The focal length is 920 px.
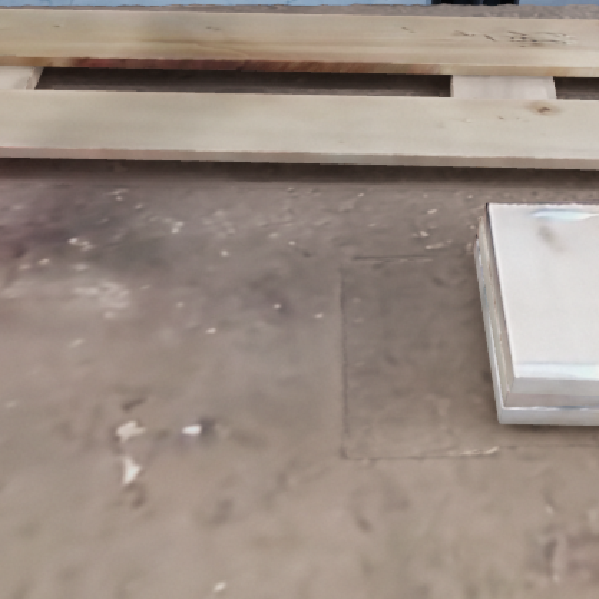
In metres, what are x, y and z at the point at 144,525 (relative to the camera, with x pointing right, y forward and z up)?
(-0.084, 0.494, -0.123)

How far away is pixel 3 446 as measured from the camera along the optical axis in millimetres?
535

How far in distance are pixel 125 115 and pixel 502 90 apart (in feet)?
0.98

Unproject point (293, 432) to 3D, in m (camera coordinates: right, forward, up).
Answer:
(-0.003, 0.535, -0.078)

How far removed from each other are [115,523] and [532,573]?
0.737 ft

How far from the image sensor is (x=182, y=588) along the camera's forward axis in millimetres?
466

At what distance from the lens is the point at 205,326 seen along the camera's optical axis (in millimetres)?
599

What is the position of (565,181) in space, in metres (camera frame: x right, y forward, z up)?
(0.201, 0.694, 0.088)

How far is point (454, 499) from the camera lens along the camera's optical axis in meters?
0.50

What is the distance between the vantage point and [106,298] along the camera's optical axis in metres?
0.62

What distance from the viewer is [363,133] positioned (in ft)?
2.29

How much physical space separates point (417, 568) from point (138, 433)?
182 mm

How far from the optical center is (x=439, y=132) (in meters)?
0.70

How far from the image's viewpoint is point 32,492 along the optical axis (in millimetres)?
511

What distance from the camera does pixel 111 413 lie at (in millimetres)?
550

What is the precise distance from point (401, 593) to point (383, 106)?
1.311ft

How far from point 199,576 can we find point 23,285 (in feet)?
0.85
